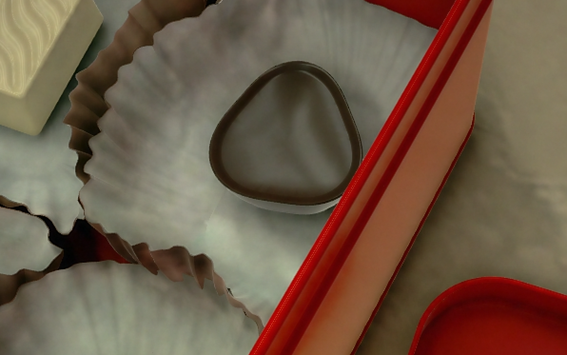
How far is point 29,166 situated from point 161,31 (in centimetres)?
4.5

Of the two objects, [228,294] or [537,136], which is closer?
[228,294]

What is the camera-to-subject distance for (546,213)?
302mm

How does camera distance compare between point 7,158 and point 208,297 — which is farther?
point 7,158

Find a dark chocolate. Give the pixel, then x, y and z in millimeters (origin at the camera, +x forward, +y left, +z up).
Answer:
[252,147], at (292, 7, 6)

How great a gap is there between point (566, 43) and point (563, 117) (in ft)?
0.068

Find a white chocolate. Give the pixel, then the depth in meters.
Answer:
(9,90), 0.302 meters

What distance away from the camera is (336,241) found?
0.762 feet

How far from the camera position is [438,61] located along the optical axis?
247 mm

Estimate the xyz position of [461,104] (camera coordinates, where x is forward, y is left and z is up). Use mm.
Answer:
(283, -37, 15)

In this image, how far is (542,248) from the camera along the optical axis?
0.298 m

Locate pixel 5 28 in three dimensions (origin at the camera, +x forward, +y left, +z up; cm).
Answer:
(31.0, 6.4, 3.4)

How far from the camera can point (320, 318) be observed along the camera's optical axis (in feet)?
0.788

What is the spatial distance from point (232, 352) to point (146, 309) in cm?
2.2

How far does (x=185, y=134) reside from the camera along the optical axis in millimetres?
306

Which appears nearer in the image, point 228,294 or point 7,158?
point 228,294

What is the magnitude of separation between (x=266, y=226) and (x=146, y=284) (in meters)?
0.032

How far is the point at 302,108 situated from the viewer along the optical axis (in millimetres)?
295

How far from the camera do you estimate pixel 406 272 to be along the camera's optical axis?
29.6 centimetres
